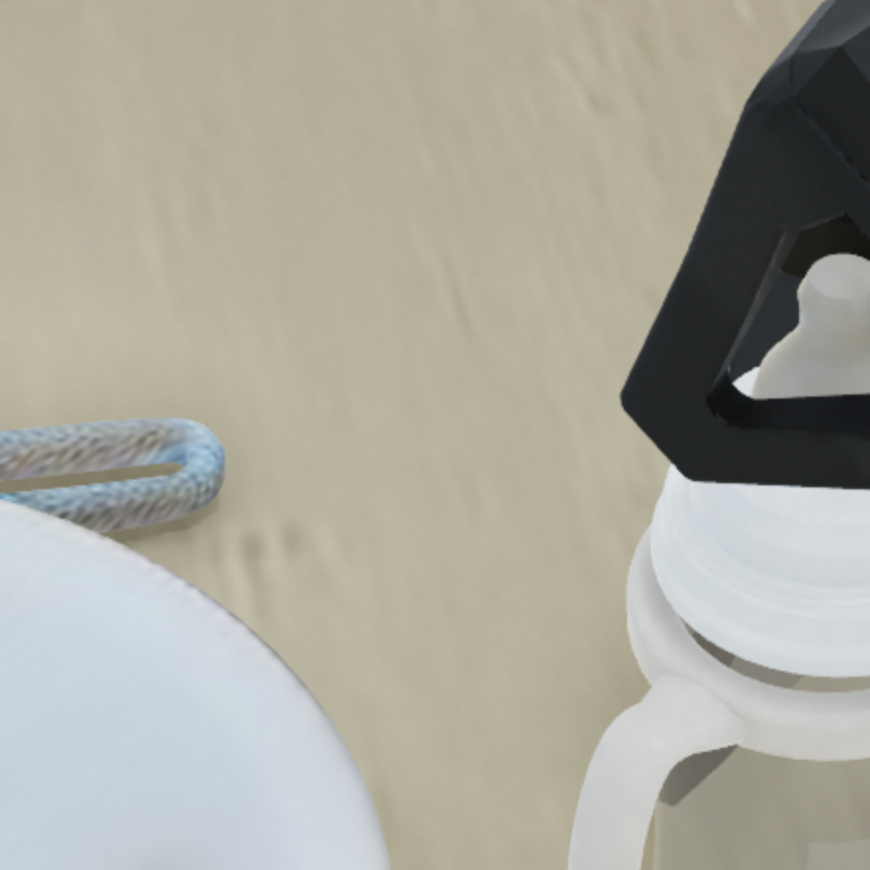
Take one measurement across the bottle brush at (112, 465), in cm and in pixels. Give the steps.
Real size ≈ 1.9 cm
Edge pixels: (109, 420), (117, 530)
Size in pixels = √((117 − 109)² + (530 − 420)²) = 110 px
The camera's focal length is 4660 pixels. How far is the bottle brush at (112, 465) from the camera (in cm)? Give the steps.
Distance from the camera = focal length × real size / size in pixels = 4660 × 1.9 / 110 = 80.5 cm
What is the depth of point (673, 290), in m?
0.547
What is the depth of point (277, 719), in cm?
68.0
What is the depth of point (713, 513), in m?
0.639
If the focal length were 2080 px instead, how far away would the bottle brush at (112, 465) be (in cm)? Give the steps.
Distance from the camera = focal length × real size / size in pixels = 2080 × 1.9 / 110 = 35.9 cm
